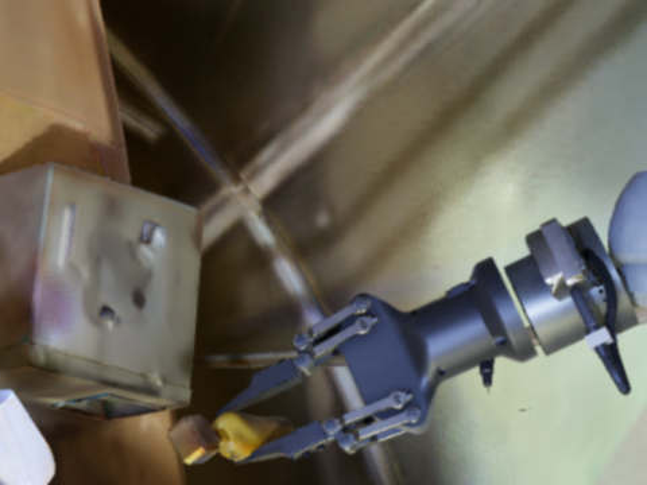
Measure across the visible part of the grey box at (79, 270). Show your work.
Physical span: about 17.2 cm
Endpoints: (64, 410), (91, 172)
Span in pixels = sqrt((91 - 64)^2 + (410 - 172)^2) = 240 px
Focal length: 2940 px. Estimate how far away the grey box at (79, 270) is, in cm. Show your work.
Distance from the camera = focal length * physical span / span in pixels = 2940 * 17.2 / 240 = 210.7 cm
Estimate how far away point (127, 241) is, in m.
2.03
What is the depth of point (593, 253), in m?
1.79
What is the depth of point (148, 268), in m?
2.04
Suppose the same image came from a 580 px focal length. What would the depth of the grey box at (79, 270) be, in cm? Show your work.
Distance from the camera = focal length * physical span / span in pixels = 580 * 17.2 / 240 = 41.6 cm
